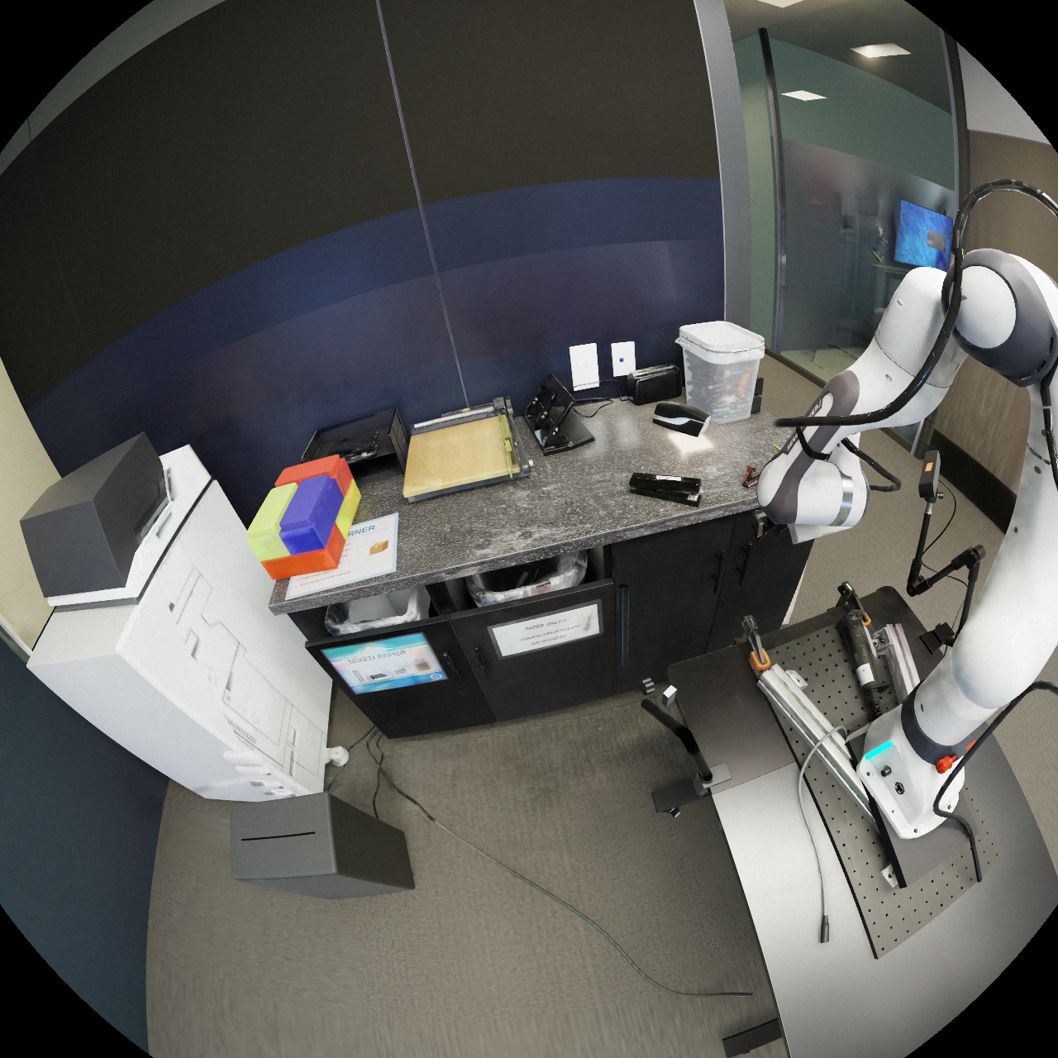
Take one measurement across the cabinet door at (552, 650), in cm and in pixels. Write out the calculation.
Real size ≈ 39.8 cm
Opposite edges: (473, 668), (614, 637)
Size in the image = √((614 - 473)² + (668 - 637)²) = 144 px
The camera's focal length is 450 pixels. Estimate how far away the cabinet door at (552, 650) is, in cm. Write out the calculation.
Distance from the camera = focal length × real size / size in the image = 450 × 39.8 / 144 = 124.4 cm
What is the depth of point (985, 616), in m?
0.259
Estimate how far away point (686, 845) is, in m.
1.071
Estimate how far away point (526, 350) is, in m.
1.258
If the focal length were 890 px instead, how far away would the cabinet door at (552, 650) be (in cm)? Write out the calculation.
Distance from the camera = focal length × real size / size in the image = 890 × 39.8 / 144 = 246.0 cm
